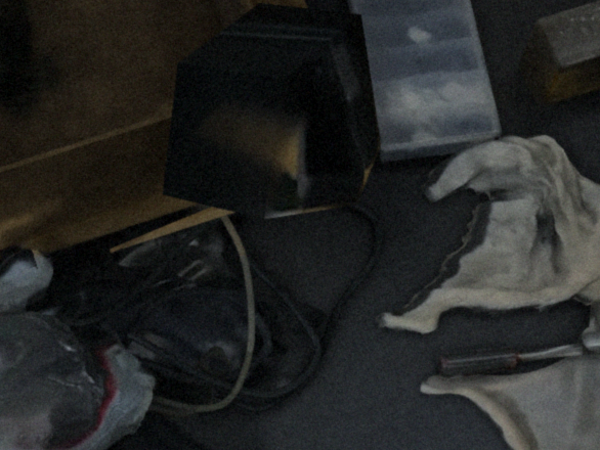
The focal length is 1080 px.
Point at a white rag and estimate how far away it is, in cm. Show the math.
Pixel: (556, 242)
Edges: (503, 135), (523, 307)
Apparent size = sqrt((523 - 503)^2 + (307 - 135)^2) = 173 px
Real size: about 15.7 cm
Distance = focal length * real size / apparent size = 1080 * 15.7 / 173 = 98.0 cm
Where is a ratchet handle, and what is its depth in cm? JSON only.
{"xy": [484, 359], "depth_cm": 89.4}
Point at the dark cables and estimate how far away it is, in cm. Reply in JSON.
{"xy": [142, 285], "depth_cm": 90.5}
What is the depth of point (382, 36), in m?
0.99
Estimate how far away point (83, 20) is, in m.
1.00
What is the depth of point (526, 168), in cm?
92.9
